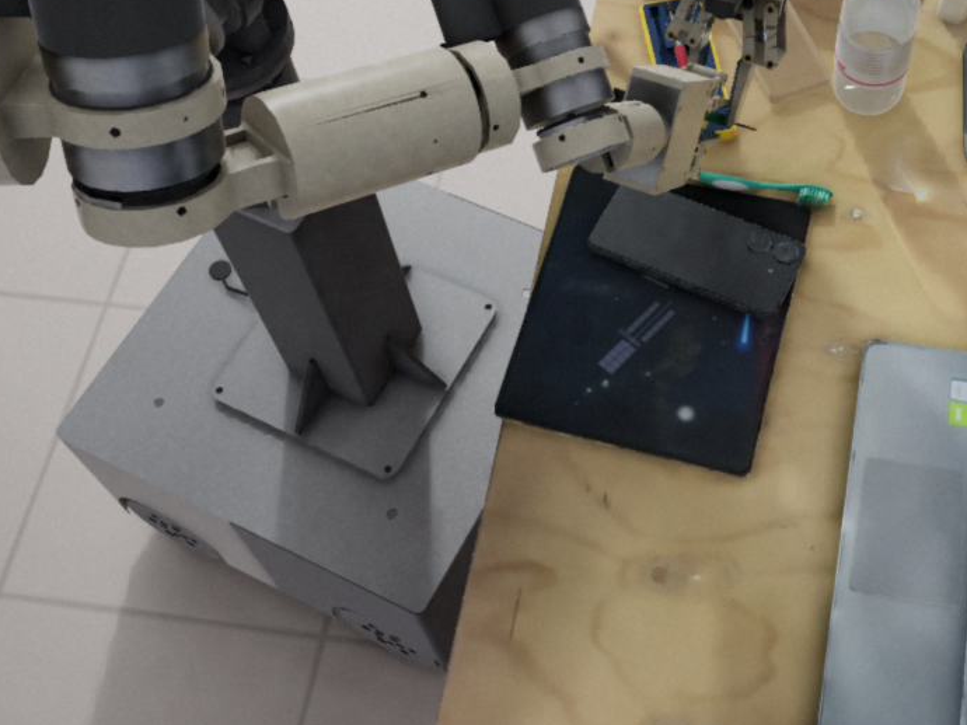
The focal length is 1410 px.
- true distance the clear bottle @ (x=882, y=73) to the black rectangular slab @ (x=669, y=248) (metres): 0.24
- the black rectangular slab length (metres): 0.17
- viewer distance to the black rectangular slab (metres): 1.19
